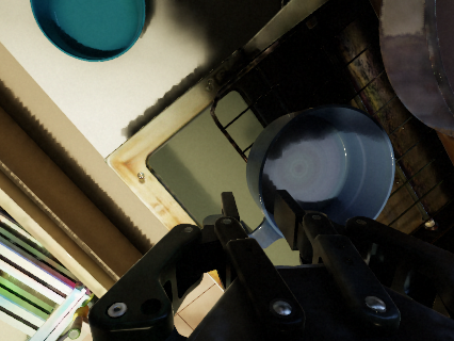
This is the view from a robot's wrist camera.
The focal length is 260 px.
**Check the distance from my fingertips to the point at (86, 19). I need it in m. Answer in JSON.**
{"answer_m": 0.303}

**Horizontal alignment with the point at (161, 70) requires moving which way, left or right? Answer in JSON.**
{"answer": "left"}

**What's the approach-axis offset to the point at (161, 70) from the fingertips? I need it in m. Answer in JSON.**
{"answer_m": 0.213}

